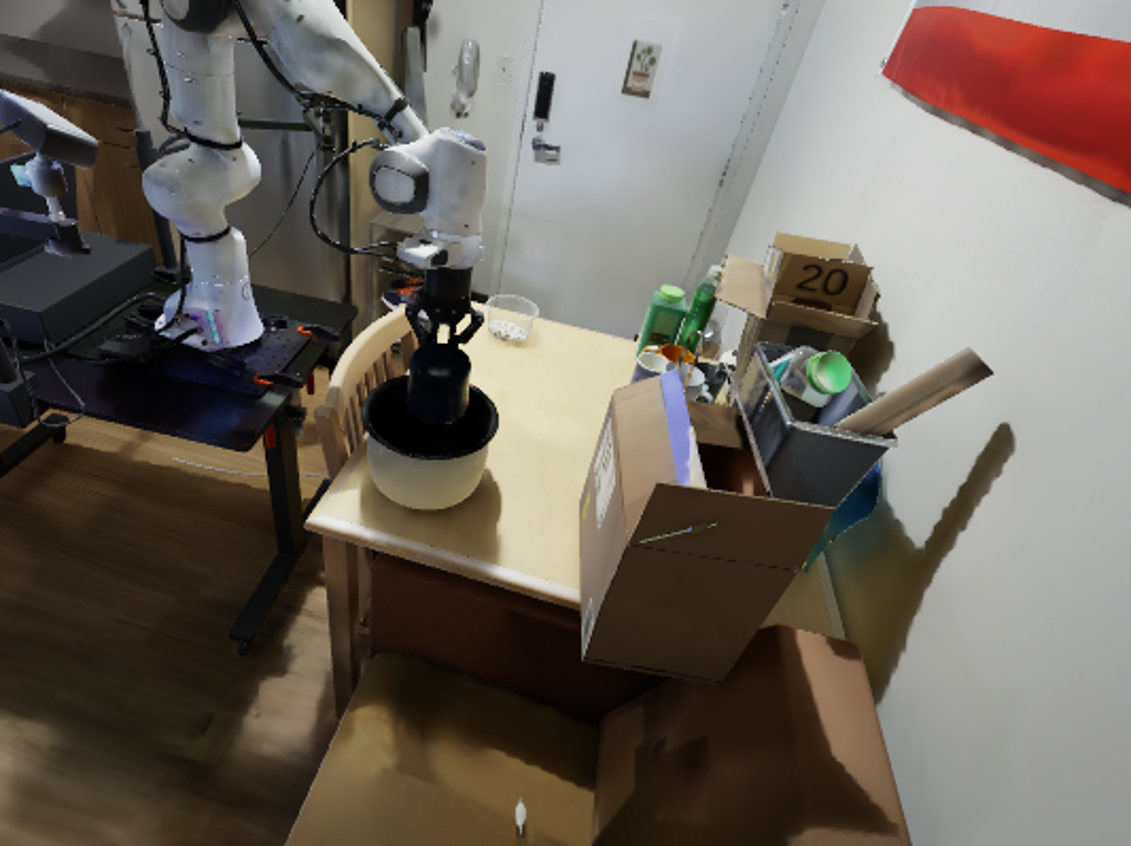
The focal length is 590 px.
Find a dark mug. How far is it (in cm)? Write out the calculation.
Location: (433, 378)
Edge pixels: (435, 423), (441, 344)
Size in the image = sqrt((441 - 435)^2 + (423 - 344)^2) = 79 px
Physical size: about 13.1 cm
Distance = focal length * physical size / size in the image = 590 * 13.1 / 79 = 97.8 cm
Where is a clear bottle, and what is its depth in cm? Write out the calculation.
Location: (796, 365)
Edge pixels: (792, 352), (815, 406)
Size in the image = sqrt((815 - 792)^2 + (406 - 352)^2) = 59 px
Physical size: about 8.5 cm
Distance = focal length * physical size / size in the image = 590 * 8.5 / 59 = 85.0 cm
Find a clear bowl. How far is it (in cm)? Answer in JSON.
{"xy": [503, 312], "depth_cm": 161.1}
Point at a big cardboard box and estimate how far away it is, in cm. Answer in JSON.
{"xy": [644, 567], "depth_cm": 72.5}
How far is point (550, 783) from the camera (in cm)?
102.6
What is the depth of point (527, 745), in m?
1.06
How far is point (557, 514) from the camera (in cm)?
109.3
